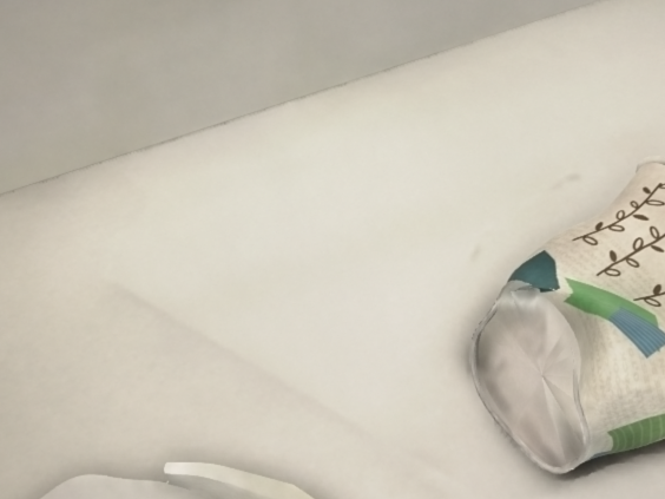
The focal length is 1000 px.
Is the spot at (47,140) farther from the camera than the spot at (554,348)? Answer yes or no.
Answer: yes
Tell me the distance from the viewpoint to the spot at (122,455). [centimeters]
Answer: 36 cm
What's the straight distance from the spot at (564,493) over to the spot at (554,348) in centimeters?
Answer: 5 cm
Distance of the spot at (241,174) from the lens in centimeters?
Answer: 45 cm
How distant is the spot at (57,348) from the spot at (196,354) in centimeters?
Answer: 5 cm
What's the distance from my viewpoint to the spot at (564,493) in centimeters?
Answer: 34 cm
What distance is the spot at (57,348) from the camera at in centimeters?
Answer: 39 cm
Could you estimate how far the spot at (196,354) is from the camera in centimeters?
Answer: 39 cm
